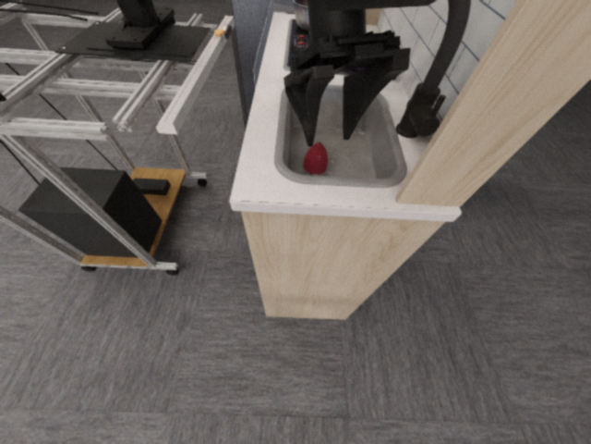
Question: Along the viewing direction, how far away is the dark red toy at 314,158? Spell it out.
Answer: three hundred eighty-two millimetres

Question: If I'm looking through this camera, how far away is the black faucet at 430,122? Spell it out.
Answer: three hundred ten millimetres

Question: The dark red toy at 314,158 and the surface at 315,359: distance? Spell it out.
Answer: six hundred fifty-two millimetres

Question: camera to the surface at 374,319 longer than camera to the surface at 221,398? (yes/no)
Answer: yes

